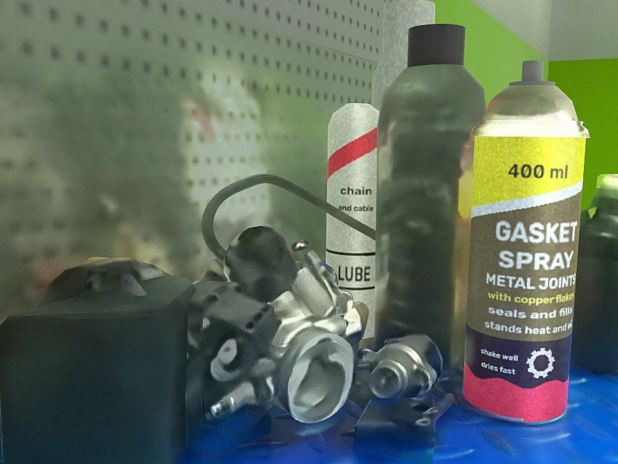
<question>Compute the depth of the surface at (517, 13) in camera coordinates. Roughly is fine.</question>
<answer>53 in</answer>
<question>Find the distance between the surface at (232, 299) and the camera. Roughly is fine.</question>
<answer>12 in</answer>
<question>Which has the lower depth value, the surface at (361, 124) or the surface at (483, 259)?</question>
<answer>the surface at (483, 259)</answer>
